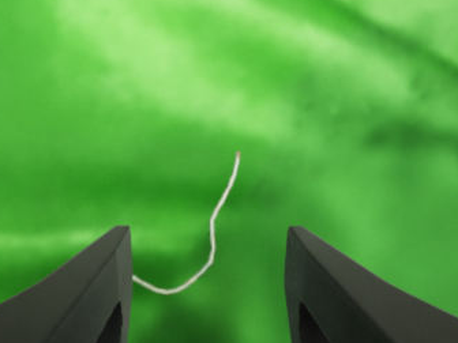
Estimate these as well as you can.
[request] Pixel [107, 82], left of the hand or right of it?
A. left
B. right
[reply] A. left
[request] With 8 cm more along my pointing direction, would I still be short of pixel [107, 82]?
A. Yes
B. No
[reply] B. No
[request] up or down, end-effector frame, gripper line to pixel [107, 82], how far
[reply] Up by 1.8 cm.
